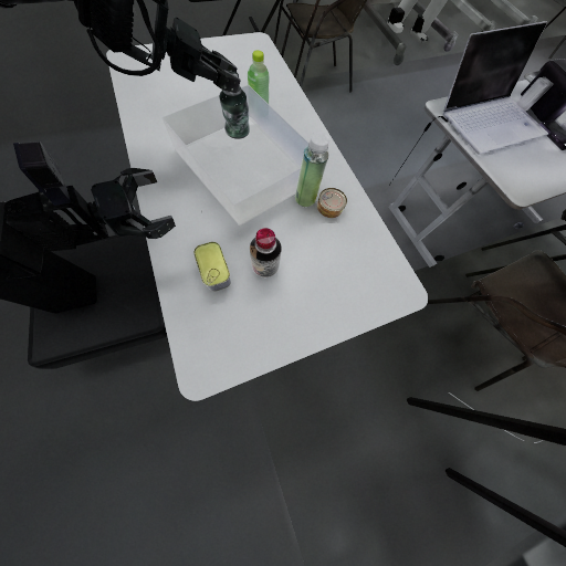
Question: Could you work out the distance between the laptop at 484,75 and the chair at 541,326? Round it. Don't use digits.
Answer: one hundred five centimetres

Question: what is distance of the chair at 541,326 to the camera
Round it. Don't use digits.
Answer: ninety-six centimetres

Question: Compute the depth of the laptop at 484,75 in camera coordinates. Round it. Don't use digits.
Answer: ninety-one centimetres

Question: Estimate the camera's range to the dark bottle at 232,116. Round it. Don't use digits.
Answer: fifty-five centimetres

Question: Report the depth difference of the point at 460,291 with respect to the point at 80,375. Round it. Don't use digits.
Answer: twenty-nine centimetres

